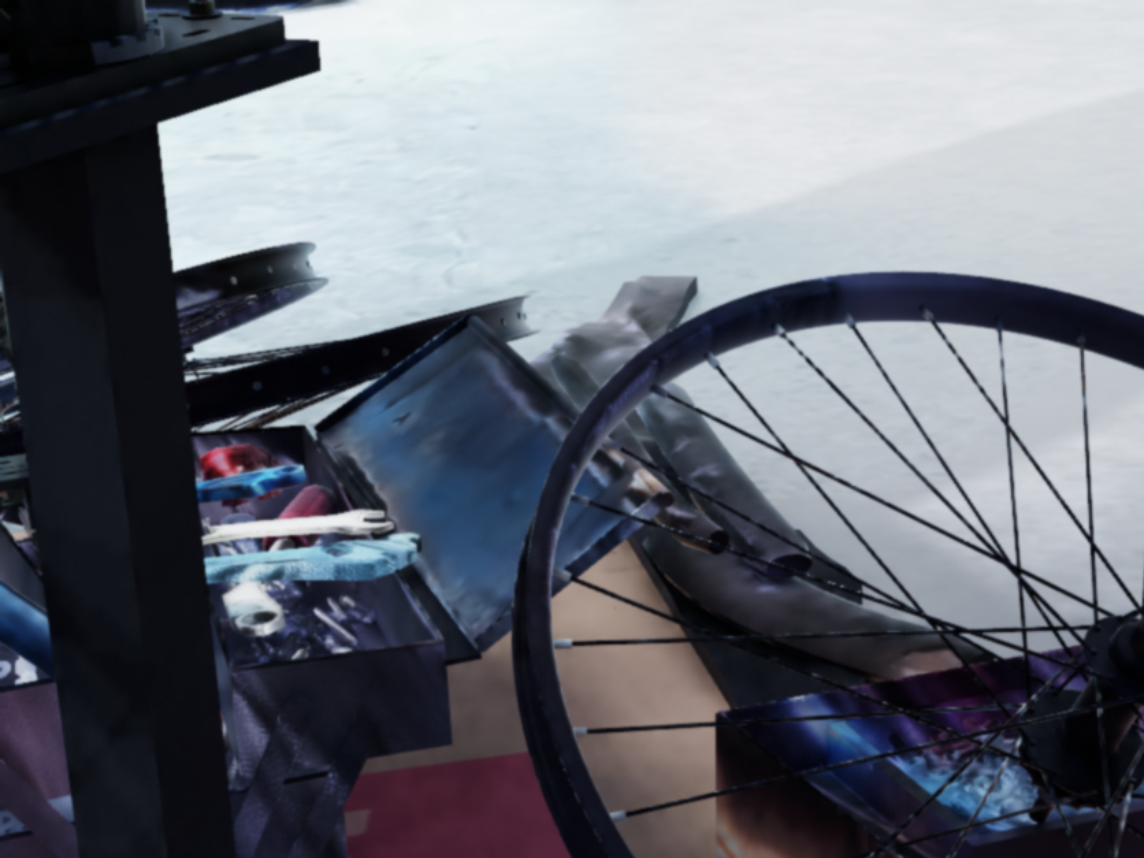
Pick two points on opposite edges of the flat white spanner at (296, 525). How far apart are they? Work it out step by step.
Real size ≈ 7.9 cm
Edges: (209, 531), (365, 521)
Size in the image = √((365 − 209)² + (531 − 521)²) = 156 px
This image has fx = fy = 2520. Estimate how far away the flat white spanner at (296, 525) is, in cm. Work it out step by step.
Depth = focal length × real size ÷ size in the image = 2520 × 7.9 ÷ 156 = 127.6 cm
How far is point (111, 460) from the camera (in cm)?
94.6
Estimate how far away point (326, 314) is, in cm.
227.2
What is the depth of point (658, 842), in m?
1.267
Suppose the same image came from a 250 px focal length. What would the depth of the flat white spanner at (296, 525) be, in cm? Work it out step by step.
Depth = focal length × real size ÷ size in the image = 250 × 7.9 ÷ 156 = 12.7 cm
